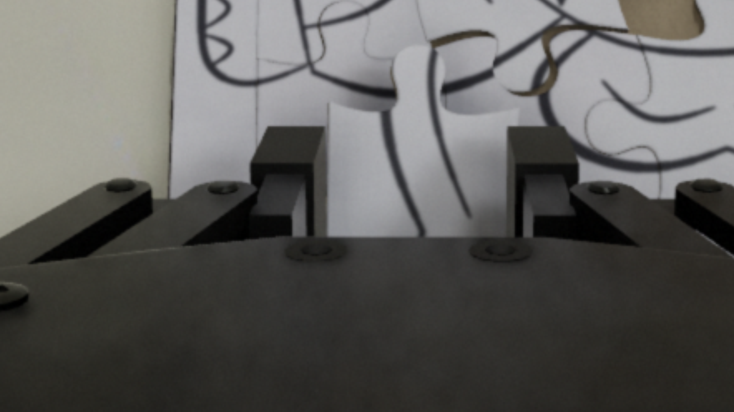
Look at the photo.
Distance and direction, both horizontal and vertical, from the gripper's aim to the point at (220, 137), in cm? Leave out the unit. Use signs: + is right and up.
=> -2.8, +0.0
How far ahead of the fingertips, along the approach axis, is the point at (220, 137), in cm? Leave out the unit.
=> 2.8
